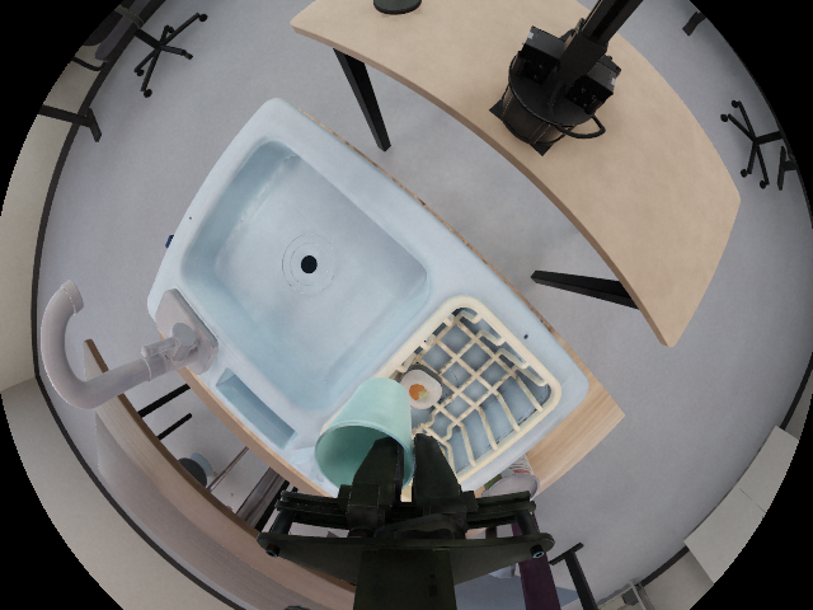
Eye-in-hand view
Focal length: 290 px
**in my own camera frame should I move up or down so I'm pointing straight at the toy faucet spout at [132, 376]**
up

**Which gripper-frame move puts the fingers right at the yellow dish rack at [390, 370] in mm?**
13 to the left, then 14 up, then 84 forward

**Operator question: is the toy faucet spout at [132, 376] to the gripper's left in this view? Answer yes or no.**
Yes.

**how far do I still have to push forward to be even with the toy faucet spout at [132, 376]
[mm] Number only.**
13

